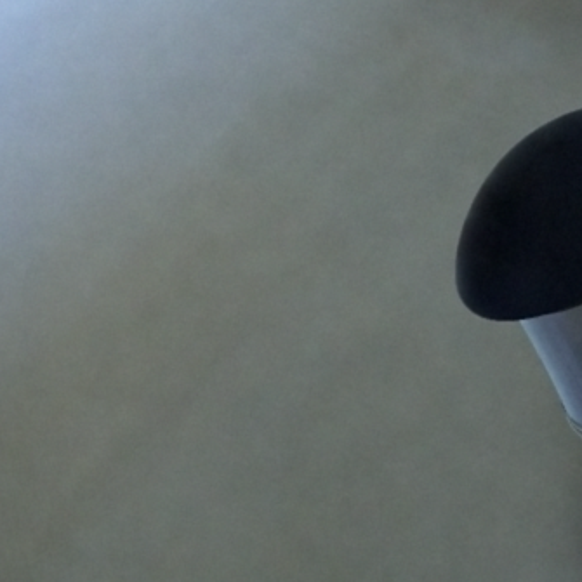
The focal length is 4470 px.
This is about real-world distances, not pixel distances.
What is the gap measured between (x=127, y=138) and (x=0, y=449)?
127mm

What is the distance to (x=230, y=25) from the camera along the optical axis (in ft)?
3.963

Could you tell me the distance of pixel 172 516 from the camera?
101.8cm

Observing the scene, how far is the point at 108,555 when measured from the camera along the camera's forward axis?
1022 mm

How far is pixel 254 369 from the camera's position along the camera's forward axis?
3.442 ft

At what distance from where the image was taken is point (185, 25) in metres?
1.226

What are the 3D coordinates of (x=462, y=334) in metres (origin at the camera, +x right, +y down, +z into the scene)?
(0.039, 0.010, 1.003)

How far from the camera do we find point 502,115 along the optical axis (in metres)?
1.073

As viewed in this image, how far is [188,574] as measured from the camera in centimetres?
99.4

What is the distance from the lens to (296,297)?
106.4 cm

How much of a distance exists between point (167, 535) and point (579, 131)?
197 millimetres

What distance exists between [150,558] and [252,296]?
93 mm

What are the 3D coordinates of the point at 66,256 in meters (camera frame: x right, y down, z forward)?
(-0.058, -0.009, 1.157)

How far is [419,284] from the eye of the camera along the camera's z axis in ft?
3.390

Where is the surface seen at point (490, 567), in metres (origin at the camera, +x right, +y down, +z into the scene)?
(0.041, 0.057, 0.922)
